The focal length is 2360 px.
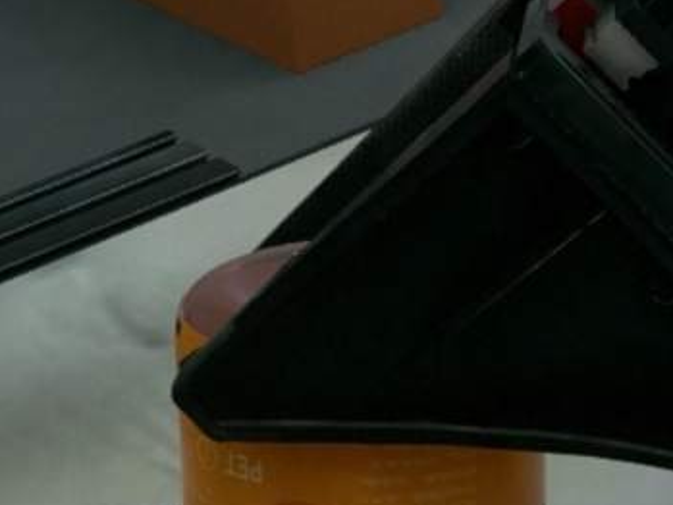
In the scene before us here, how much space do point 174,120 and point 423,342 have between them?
3.234 ft

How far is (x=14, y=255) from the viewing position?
3.760 ft

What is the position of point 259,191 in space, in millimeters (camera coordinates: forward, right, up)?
(1164, -38, 30)

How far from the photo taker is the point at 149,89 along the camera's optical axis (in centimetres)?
138.4

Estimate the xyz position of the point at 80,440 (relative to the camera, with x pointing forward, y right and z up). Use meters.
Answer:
(0.980, -0.106, -0.078)

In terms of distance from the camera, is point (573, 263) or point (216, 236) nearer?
point (573, 263)

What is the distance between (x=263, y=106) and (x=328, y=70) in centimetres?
5.6

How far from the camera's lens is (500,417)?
369mm

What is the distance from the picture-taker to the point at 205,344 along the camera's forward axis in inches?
14.80

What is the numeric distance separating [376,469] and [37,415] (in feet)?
2.085

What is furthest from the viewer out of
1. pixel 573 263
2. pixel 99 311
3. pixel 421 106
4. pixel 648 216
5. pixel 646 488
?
pixel 99 311

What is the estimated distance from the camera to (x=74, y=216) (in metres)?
1.176

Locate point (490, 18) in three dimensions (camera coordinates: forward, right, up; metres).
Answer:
(0.427, 0.028, 0.042)

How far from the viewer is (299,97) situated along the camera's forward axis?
1.351m

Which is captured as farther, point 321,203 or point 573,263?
point 321,203

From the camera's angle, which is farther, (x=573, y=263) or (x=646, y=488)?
(x=646, y=488)

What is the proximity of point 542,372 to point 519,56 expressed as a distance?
55 mm

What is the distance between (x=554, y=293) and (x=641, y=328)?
0.014m

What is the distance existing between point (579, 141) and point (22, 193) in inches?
34.99

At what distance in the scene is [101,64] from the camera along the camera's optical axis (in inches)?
56.07

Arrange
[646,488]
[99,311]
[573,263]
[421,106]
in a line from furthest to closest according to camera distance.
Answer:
[99,311] → [646,488] → [421,106] → [573,263]

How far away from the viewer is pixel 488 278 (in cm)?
36.0

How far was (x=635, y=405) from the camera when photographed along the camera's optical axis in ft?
1.204
